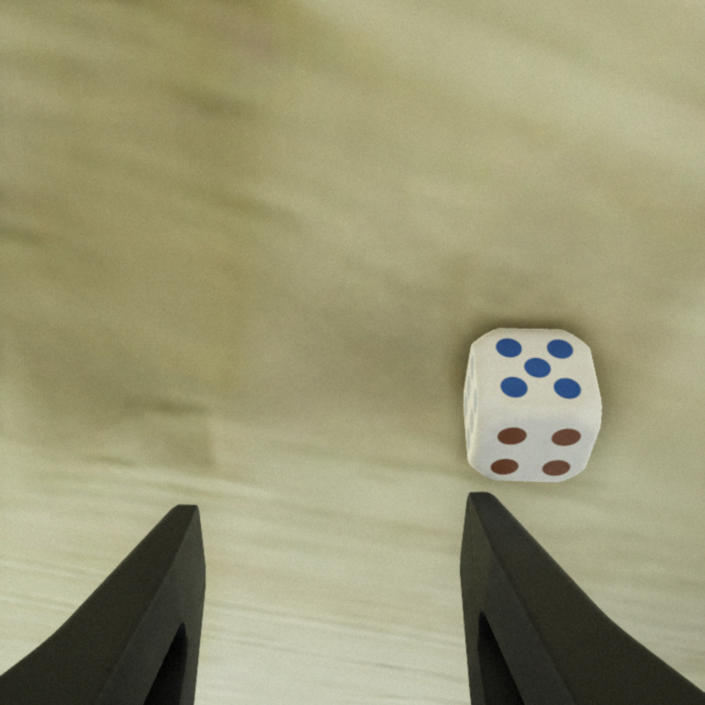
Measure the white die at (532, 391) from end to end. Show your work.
Physical size: about 1.8 cm
Edge pixels: (531, 480), (534, 328)
Apparent size = sqrt((534 - 531)^2 + (480 - 328)^2) = 152 px
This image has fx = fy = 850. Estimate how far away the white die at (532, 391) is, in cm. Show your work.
Distance from the camera = focal length * physical size / apparent size = 850 * 1.8 / 152 = 10.1 cm
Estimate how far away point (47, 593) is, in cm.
16.0
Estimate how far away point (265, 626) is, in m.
0.168
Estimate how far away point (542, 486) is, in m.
0.128
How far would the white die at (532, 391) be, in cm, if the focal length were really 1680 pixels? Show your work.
Distance from the camera = focal length * physical size / apparent size = 1680 * 1.8 / 152 = 19.9 cm
